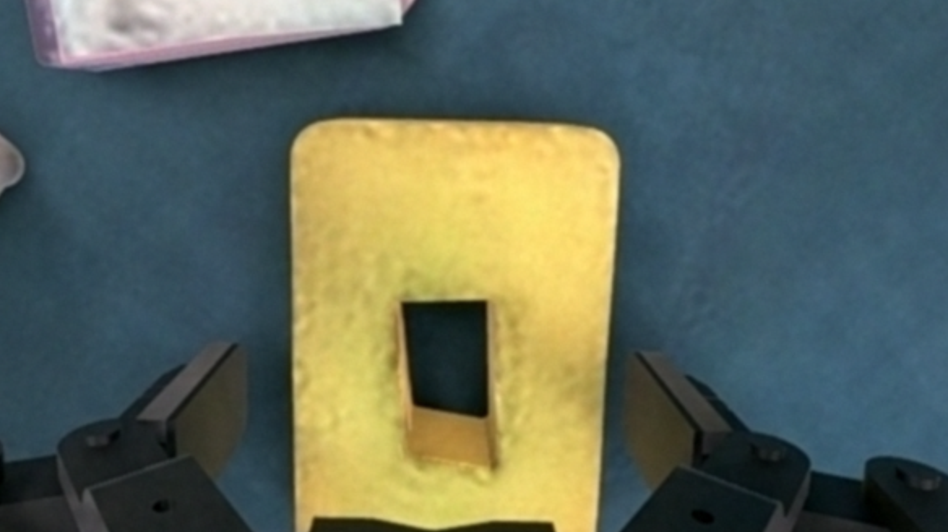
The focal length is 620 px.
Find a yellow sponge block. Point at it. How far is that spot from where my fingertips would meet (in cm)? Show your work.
Where the fingertips would meet: pixel (435, 378), depth: about 14.6 cm
Yellow sponge block: pixel (357, 263), depth: about 13.5 cm
Ahead = object depth - fingertip depth = 13.5 - 14.6 = -1.1 cm
Right of the fingertips: about -1.7 cm
Down from the fingertips: about -2.8 cm
Straight-line distance = sqrt(ahead^2 + right^2 + down^2) = sqrt((-1.1)^2 + (-1.7)^2 + (-2.8)^2) = 3.5 cm
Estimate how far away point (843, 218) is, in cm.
15.9
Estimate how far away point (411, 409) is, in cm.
16.1
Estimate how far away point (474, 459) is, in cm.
14.5
